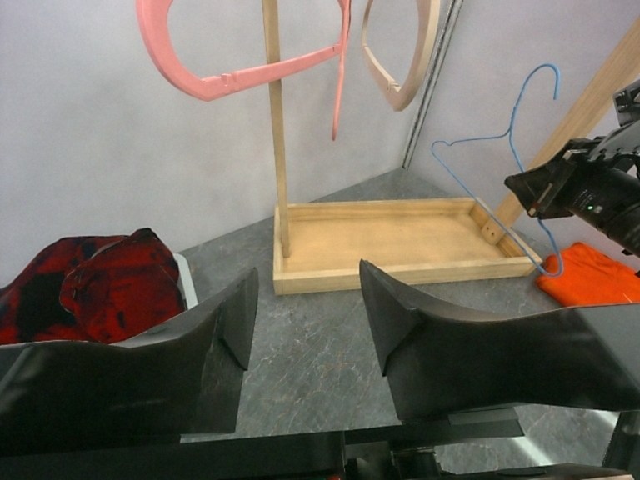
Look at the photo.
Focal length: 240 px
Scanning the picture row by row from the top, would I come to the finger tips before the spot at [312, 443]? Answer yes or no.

Yes

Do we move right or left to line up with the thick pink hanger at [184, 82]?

Left

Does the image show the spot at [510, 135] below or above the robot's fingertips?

Above

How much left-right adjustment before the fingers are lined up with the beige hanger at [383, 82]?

Right by 8.7 centimetres

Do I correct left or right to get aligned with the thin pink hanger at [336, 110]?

Right

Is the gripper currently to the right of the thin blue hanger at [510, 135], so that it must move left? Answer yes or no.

No

